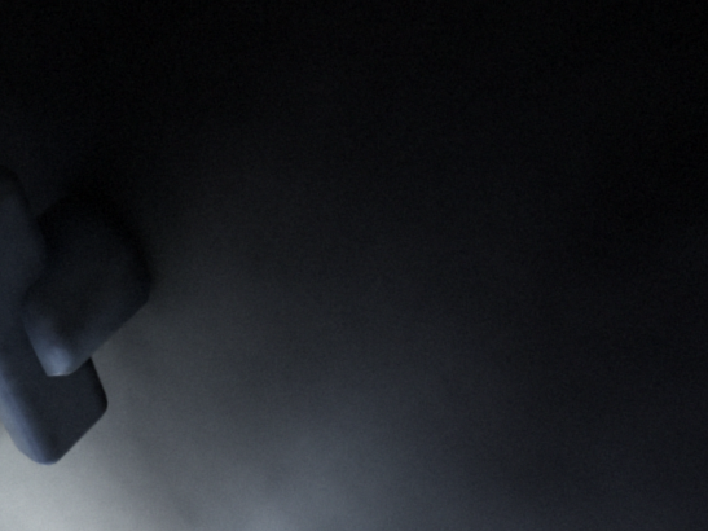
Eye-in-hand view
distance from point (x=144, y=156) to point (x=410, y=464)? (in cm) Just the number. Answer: 6.8
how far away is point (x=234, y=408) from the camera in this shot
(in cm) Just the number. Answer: 17.2
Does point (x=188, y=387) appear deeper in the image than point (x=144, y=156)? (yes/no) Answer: Yes.
